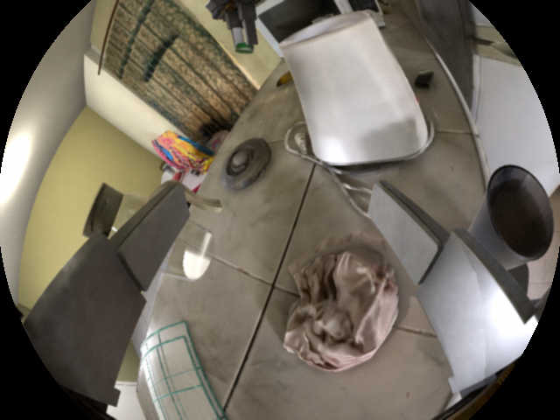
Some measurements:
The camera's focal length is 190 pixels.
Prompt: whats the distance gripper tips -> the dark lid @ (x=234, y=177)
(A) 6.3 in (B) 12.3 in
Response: B

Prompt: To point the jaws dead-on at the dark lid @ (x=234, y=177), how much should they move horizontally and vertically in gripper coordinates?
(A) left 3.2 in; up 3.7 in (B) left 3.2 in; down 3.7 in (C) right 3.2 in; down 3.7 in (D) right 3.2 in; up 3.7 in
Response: B

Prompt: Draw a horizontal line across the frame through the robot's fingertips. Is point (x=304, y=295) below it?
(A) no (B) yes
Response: B

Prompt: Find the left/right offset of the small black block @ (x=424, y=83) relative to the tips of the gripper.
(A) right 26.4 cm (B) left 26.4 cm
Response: A

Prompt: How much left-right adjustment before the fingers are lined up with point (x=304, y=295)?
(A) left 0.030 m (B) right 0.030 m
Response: B

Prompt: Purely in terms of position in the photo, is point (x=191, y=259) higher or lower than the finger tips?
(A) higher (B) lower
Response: B

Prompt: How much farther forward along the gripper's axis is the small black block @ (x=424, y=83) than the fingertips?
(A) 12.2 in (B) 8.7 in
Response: B

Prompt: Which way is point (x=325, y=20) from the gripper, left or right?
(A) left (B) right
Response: B

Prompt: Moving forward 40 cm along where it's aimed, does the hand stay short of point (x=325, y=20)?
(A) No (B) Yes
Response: A

